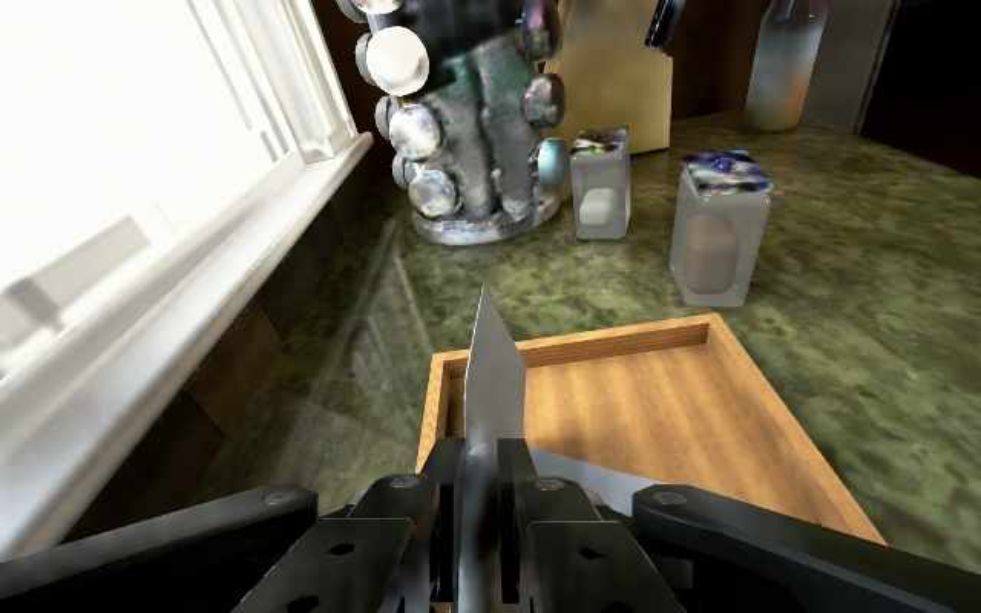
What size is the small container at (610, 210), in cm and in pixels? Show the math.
Real span: about 7.9 cm
Edges: (600, 153), (600, 238)
Span in the image = 238 - 153 = 85 px
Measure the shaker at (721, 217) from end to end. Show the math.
Real span: about 10.3 cm
Edges: (711, 307), (729, 151)
Span in the image = sqrt((729 - 711)^2 + (307 - 151)^2) = 157 px
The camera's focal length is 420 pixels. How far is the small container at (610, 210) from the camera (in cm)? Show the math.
Distance from the camera = focal length * real span / span in the image = 420 * 7.9 / 85 = 39.0 cm
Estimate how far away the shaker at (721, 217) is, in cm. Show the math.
Distance from the camera = focal length * real span / span in the image = 420 * 10.3 / 157 = 27.6 cm
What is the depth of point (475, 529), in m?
0.10
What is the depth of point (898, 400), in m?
0.22
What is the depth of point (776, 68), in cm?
50.3
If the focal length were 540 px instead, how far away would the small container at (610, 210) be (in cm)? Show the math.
Distance from the camera = focal length * real span / span in the image = 540 * 7.9 / 85 = 50.2 cm
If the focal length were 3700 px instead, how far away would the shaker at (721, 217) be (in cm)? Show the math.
Distance from the camera = focal length * real span / span in the image = 3700 * 10.3 / 157 = 242.7 cm
